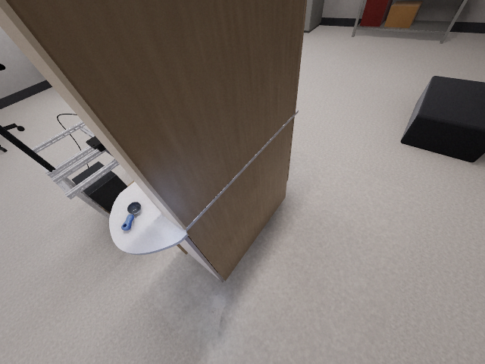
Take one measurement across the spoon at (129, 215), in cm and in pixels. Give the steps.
Actual span ≈ 8.5 cm
Edges: (123, 229), (137, 201)
Apparent span = √((137 − 123)² + (229 − 201)²) = 31 px
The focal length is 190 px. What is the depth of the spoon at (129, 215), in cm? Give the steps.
Depth = focal length × actual span ÷ apparent span = 190 × 8.5 ÷ 31 = 52.1 cm
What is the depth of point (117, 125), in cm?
27.7
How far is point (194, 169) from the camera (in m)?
0.443
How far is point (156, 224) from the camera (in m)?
0.528
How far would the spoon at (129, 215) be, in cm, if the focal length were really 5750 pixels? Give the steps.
Depth = focal length × actual span ÷ apparent span = 5750 × 8.5 ÷ 31 = 1576.6 cm
